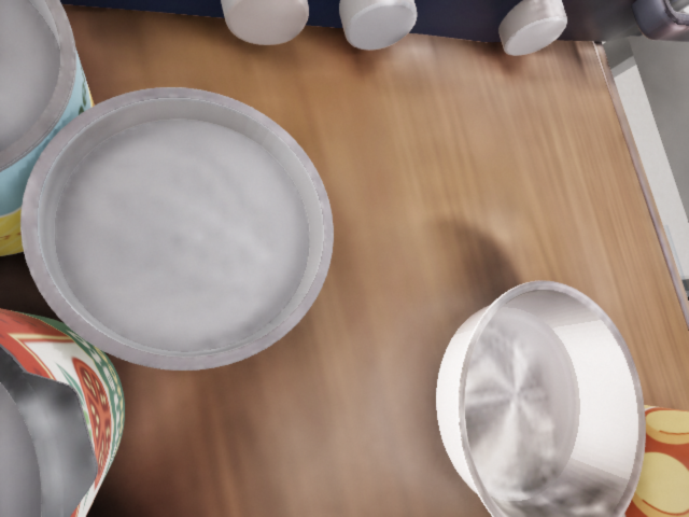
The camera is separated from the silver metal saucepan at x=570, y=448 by 0.18 m.
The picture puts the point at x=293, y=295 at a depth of 0.10 m.
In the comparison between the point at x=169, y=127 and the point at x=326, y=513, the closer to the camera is the point at x=169, y=127.
